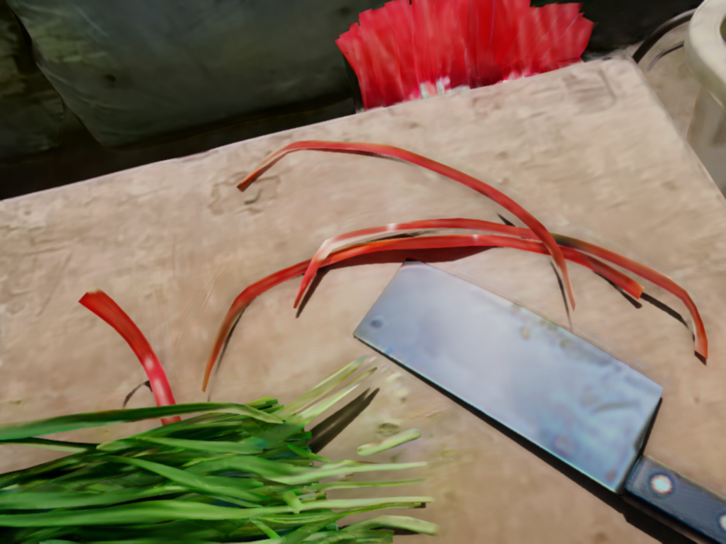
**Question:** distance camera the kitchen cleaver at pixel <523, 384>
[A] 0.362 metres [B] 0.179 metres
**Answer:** A

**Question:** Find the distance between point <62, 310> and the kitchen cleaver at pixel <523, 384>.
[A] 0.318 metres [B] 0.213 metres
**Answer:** A

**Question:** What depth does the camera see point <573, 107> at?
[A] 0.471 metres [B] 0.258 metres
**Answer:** A

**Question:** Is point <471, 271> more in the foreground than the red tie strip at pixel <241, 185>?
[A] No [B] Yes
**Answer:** B

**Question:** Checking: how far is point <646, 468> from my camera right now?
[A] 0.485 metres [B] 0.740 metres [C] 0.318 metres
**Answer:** C

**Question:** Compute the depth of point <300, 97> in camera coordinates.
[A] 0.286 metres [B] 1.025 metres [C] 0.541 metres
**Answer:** B

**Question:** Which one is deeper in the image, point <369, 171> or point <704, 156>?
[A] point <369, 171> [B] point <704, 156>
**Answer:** B

